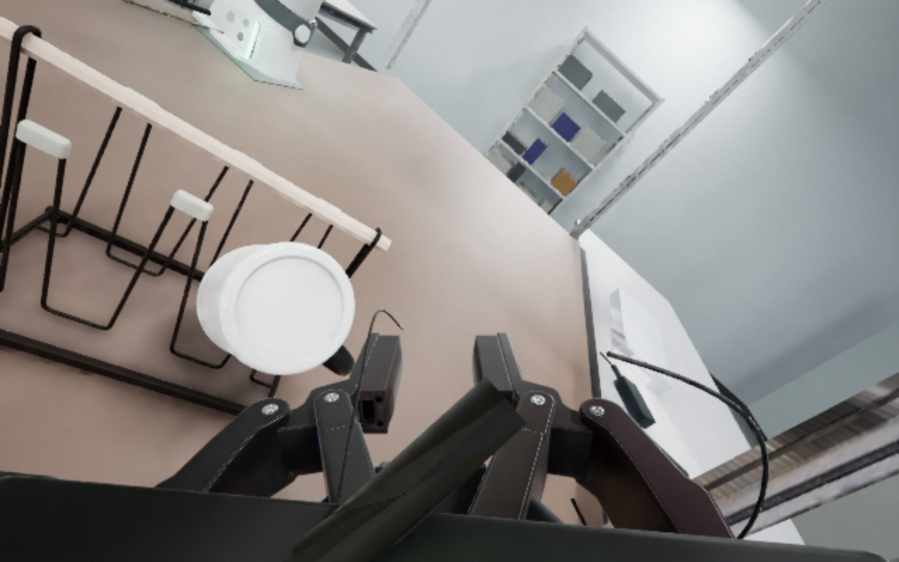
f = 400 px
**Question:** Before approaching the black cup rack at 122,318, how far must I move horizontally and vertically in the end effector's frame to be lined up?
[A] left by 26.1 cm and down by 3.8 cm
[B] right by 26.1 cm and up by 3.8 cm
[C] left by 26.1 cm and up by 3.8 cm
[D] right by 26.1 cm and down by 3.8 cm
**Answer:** A

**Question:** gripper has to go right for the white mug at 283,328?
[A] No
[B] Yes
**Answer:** A

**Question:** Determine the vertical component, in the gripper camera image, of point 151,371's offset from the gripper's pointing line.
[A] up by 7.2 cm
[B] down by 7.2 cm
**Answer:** B

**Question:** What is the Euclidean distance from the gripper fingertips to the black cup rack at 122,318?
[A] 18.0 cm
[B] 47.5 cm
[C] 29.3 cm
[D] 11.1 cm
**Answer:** C

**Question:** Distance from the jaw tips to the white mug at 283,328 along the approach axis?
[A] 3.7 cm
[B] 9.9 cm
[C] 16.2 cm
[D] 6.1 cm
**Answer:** D

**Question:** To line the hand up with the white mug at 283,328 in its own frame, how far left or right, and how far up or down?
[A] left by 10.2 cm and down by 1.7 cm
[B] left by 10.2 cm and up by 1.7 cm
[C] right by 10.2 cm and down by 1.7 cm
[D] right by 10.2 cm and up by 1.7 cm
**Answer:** A

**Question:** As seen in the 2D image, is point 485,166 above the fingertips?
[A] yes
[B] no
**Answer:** A

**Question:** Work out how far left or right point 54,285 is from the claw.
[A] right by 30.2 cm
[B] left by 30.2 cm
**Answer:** B

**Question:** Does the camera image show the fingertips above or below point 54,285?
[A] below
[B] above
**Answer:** A

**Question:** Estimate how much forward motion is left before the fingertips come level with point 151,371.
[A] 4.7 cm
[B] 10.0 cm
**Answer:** B

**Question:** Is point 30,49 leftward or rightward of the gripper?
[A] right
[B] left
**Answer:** B

